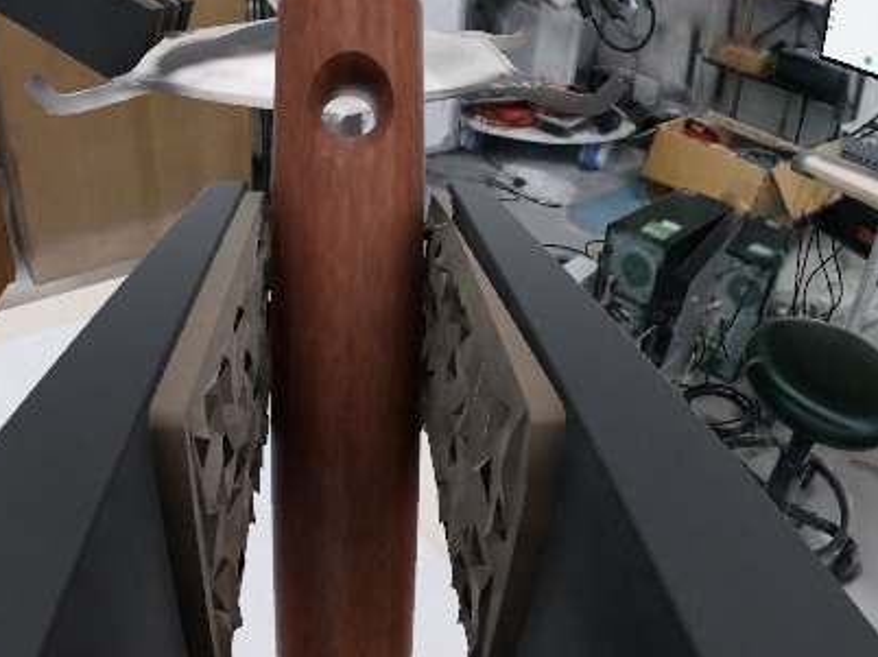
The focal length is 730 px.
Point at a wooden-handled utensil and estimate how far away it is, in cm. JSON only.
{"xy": [330, 20], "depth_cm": 7.1}
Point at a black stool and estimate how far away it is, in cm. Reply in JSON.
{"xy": [837, 409], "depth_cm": 91.9}
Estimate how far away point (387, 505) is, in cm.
7.3
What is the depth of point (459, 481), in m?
0.06
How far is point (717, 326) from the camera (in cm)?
163.5
